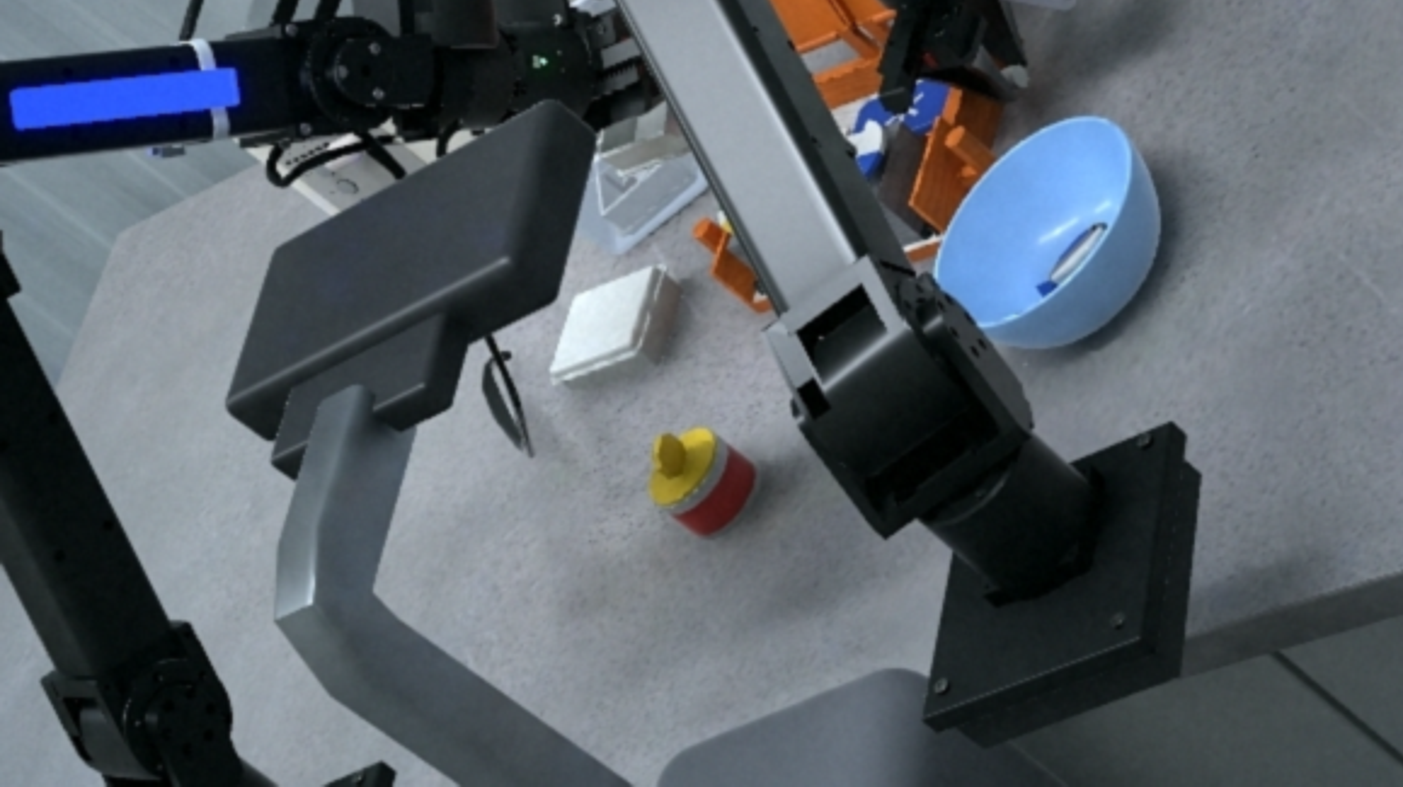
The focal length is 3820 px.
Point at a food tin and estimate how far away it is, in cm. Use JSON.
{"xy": [706, 509], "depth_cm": 205.7}
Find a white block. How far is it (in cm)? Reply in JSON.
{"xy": [633, 335], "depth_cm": 221.3}
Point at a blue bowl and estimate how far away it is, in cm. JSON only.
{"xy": [1035, 204], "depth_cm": 199.8}
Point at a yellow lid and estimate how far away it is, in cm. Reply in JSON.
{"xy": [694, 456], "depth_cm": 206.5}
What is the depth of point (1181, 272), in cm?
191.5
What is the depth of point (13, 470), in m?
1.84
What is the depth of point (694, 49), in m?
1.66
